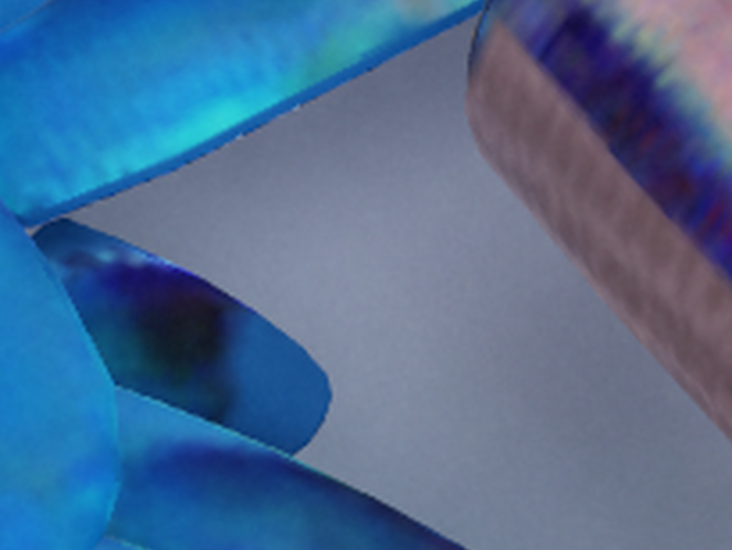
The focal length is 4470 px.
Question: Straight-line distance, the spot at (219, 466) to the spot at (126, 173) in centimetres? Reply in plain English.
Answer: The actual distance between the spot at (219, 466) and the spot at (126, 173) is close to 4.3 centimeters.

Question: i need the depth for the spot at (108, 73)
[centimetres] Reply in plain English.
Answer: The spot at (108, 73) sits 55.0 centimeters from the camera.

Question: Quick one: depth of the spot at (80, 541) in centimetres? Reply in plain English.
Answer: The range from the camera to the spot at (80, 541) is 51.3 centimeters.

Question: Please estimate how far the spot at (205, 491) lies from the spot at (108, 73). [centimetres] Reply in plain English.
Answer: The actual distance between the spot at (205, 491) and the spot at (108, 73) is close to 6.0 centimeters.

